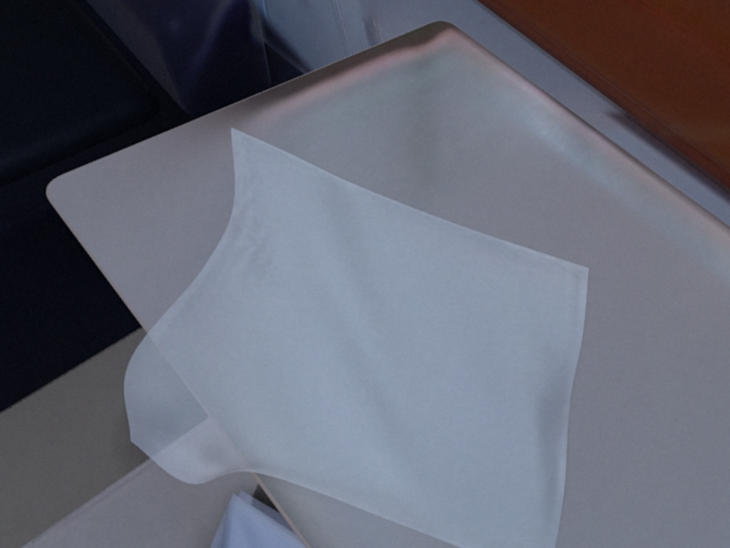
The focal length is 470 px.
Q1. Say the depth of the white cloth near <370, 393>.
A1. about 0.125 metres

Q2. If you stretched a string from point <453, 111> straight to the white cloth near <370, 393>, how long would it be?
A2. about 0.121 metres

Q3. Please give distance of point <152, 215> from point <144, 534>.
A3. about 0.245 metres

Q4. What's the straight distance from point <43, 433> over to point <161, 305>?
A4. about 1.145 metres

Q5. Which of point <152, 215> and point <618, 480> is the camera farther from?
A5. point <152, 215>

